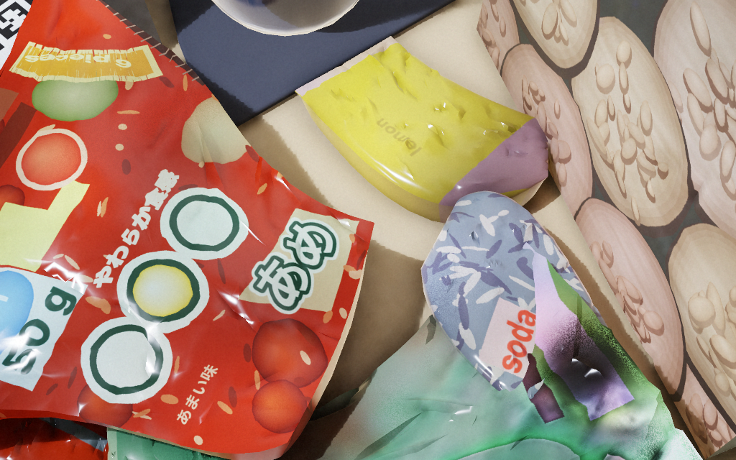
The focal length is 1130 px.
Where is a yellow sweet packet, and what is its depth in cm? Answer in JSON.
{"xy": [394, 148], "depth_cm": 45.3}
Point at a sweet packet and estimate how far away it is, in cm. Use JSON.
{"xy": [502, 323], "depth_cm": 39.6}
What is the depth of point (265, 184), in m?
0.41
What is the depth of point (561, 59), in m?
0.43
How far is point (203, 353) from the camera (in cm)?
38.0
